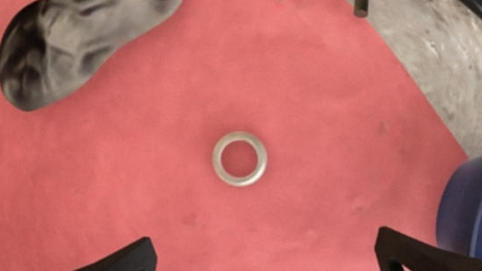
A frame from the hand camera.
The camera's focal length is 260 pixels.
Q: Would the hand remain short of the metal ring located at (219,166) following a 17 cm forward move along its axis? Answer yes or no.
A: No
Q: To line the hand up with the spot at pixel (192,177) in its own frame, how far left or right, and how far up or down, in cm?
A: 5.1 cm to the left, 1.0 cm down
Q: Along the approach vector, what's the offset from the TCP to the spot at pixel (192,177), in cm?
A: 8.3 cm
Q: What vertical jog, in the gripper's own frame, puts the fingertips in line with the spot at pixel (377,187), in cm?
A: 2.1 cm down
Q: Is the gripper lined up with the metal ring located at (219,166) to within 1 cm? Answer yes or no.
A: No
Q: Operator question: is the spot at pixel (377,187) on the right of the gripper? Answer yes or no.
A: Yes
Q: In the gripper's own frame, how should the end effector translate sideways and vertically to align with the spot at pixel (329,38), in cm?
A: 5.5 cm to the right, 8.8 cm up
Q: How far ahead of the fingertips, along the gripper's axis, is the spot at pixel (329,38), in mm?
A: 124 mm
